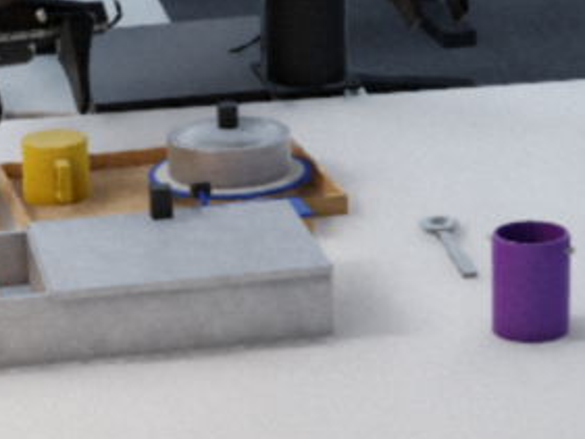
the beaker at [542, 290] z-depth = 5.3 feet
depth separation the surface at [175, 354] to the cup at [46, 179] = 0.9 feet
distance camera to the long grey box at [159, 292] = 5.3 feet
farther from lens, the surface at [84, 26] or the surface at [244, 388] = the surface at [84, 26]
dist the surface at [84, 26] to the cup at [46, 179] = 0.4 feet
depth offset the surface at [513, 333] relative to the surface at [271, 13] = -1.8 feet
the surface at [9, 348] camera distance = 5.2 feet
